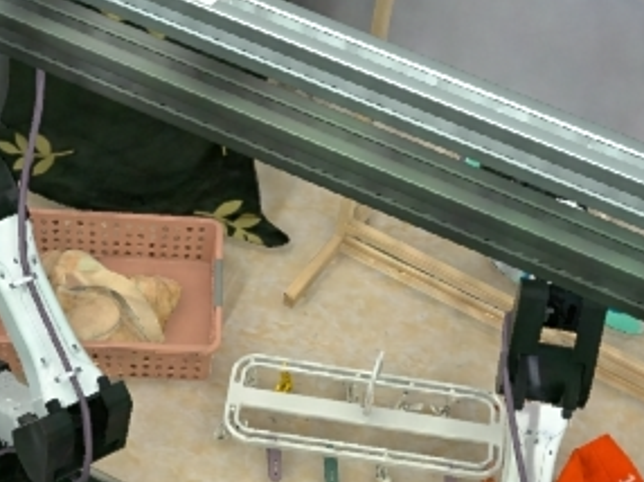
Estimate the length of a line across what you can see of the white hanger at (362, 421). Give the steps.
Physical size ≈ 32.5 cm
Opposite edges: (225, 403), (503, 440)
Apparent size = sqrt((503 - 225)^2 + (440 - 403)^2) = 280 px
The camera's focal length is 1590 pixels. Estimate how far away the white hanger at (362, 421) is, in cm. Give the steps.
Depth = focal length * physical size / apparent size = 1590 * 32.5 / 280 = 184.6 cm
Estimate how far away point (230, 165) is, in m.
2.05
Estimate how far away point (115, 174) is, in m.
2.11
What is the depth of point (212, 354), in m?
1.91
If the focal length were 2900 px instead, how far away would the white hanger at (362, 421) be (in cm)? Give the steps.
Depth = focal length * physical size / apparent size = 2900 * 32.5 / 280 = 336.6 cm
